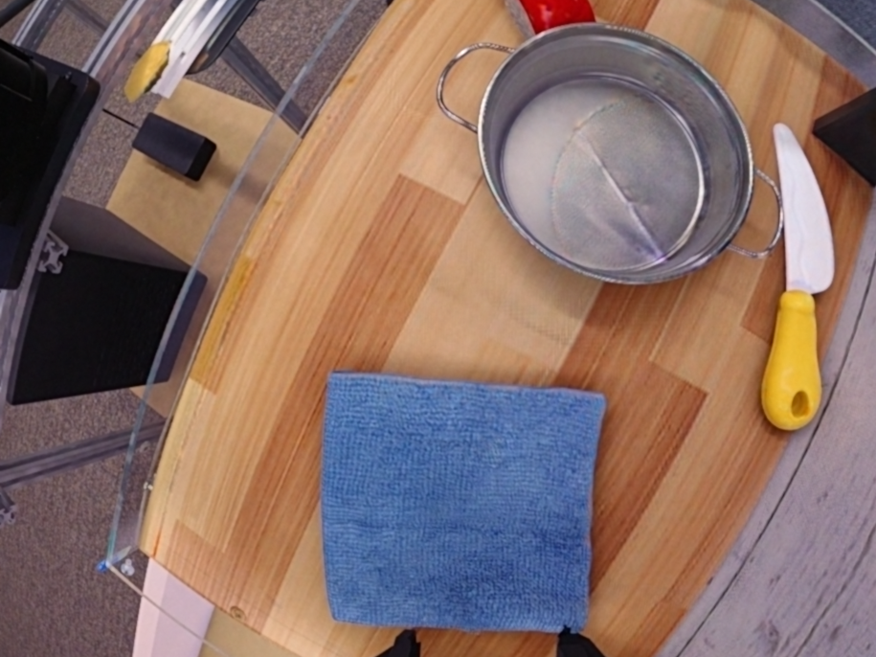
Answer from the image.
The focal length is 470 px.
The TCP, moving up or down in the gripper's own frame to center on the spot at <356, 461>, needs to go 7.1 centimeters up.
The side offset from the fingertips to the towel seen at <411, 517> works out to 2.8 centimeters left.
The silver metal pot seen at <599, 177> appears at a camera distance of 17.2 centimeters.
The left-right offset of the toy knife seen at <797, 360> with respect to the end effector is 12.2 centimeters right.
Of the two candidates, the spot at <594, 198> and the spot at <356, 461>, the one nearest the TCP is the spot at <356, 461>.
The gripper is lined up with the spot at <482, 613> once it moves 0.2 centimeters left and 0.7 centimeters up.
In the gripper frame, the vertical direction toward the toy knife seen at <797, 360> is up.
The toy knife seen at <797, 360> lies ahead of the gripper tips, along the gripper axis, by 0.6 centimeters.
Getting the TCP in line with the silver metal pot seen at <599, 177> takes 4.3 centimeters right and 17.7 centimeters up.
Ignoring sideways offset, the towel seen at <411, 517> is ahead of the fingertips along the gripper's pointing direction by 1.4 centimeters.
